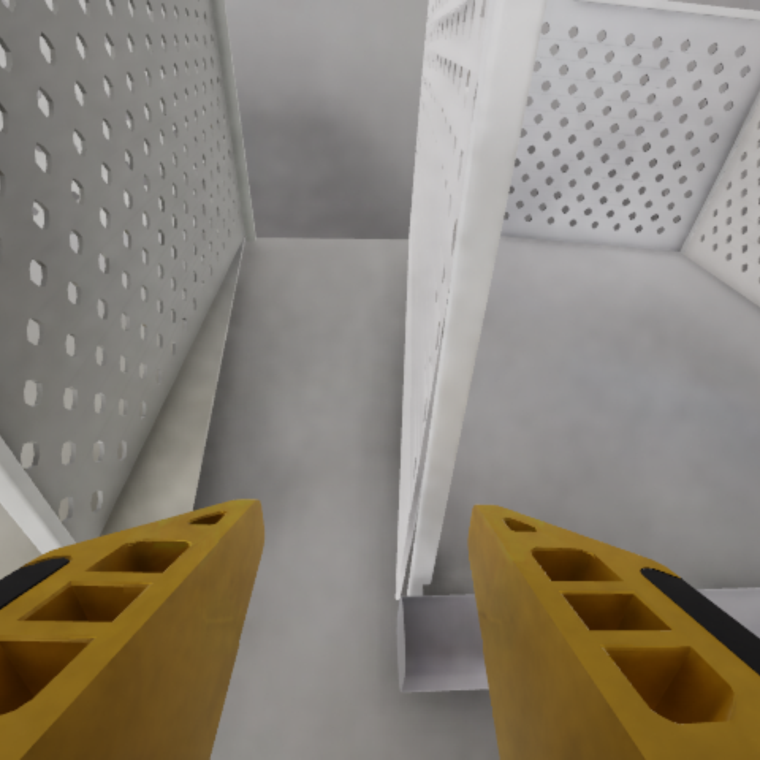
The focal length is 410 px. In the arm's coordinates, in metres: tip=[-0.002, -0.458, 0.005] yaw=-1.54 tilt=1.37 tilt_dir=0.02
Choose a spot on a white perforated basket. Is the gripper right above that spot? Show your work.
White perforated basket: pixel (672, 466)
Where the gripper would land: (363, 664)
Error right in the image ≈ 0.143 m
Error up in the image ≈ 0.071 m
Image right, in the arm's axes = (cos(yaw), sin(yaw)) = (cos(-1.54), sin(-1.54)) = (0.031, -1.000)
Image up, in the arm's axes = (-sin(yaw), cos(yaw)) = (1.000, 0.031)
Move = error right × image right + error up × image up = 0.143 × (0.031, -1.000) + 0.071 × (1.000, 0.031) = (0.075, -0.141) m
Target = tip + move = (-0.002, -0.458) + (0.075, -0.141) = (0.073, -0.599) m
Length of the move = √(0.075² + (-0.141)²) = 0.160 m
Lined up (within 0.02 m)? 0.160 ≥ 0.02, so no
